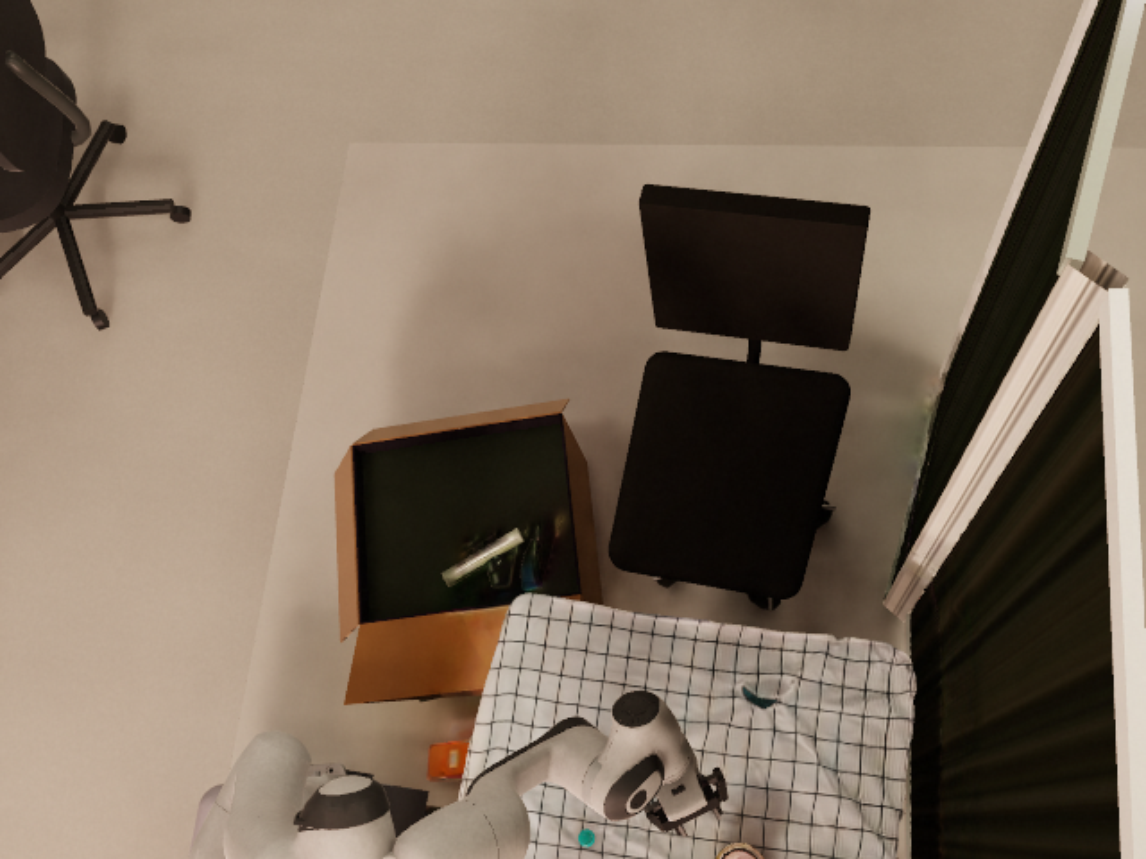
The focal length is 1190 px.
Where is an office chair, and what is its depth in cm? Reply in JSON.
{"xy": [744, 519], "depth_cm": 234.7}
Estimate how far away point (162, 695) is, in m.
2.901
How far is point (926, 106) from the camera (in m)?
3.079
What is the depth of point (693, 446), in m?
2.413
